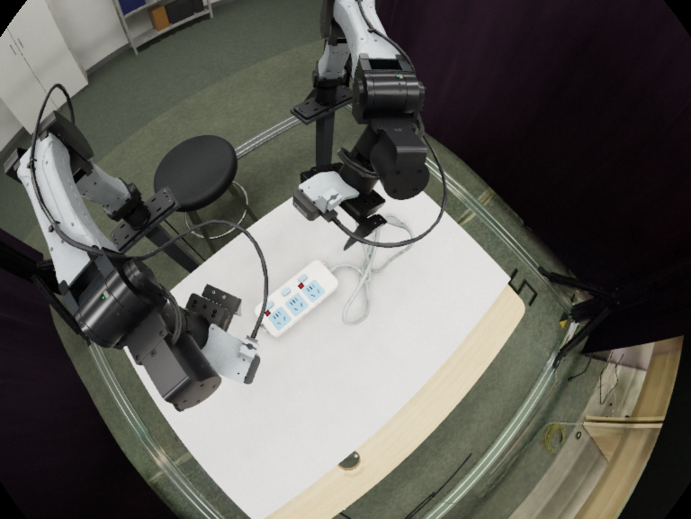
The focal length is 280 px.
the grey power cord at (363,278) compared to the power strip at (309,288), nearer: the grey power cord
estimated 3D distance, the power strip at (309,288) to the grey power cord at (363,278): 5.3 inches
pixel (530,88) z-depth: 35.8 inches
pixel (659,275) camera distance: 26.5 inches
